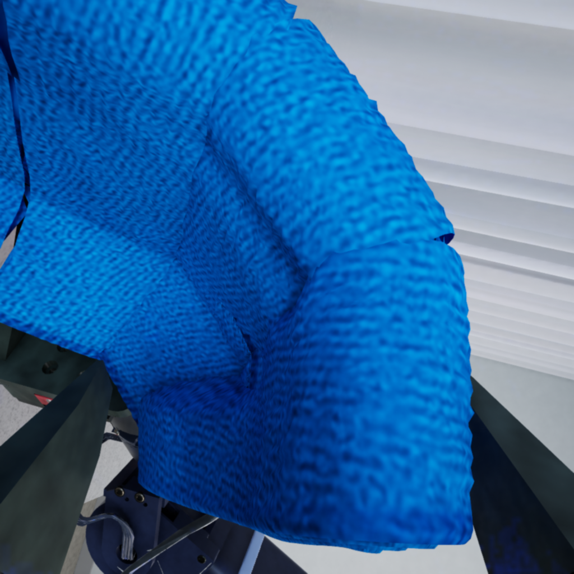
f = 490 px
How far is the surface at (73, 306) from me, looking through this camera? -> ~15.7cm.
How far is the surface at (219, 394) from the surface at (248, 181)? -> ~6.8cm.
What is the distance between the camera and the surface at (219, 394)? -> ~13.8cm.
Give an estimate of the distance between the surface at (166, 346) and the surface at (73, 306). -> ~3.3cm.
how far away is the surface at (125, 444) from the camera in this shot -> ~27.4cm.
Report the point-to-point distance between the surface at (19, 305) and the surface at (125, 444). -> ~14.4cm.
